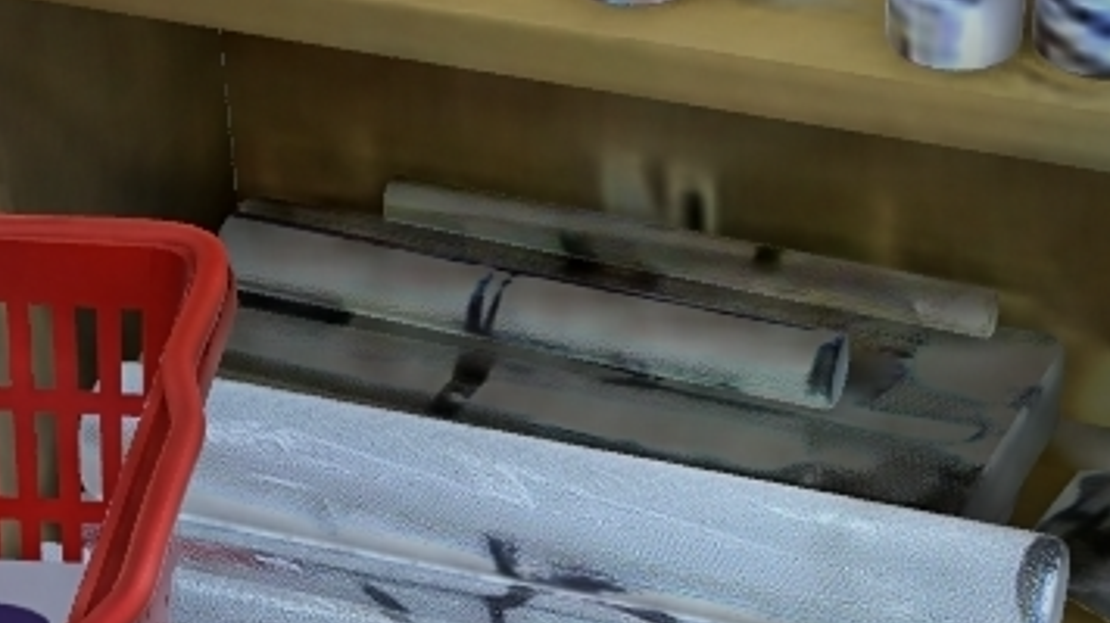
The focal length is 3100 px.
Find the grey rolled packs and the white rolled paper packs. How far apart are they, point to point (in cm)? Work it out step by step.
Grey rolled packs: at (759, 350), depth ~ 143.8 cm
White rolled paper packs: at (824, 593), depth ~ 135.3 cm
Gap in the image plane ~ 10.8 cm
Depth gap = 143.8 - 135.3 = 8.5 cm
Straight-line distance = sqrt(gap in the image plane**2 + depth gap**2) = sqrt(10.8**2 + 8.5**2) = 13.7 cm
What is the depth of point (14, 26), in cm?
133.9
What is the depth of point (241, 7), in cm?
119.3
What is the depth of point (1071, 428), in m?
1.561
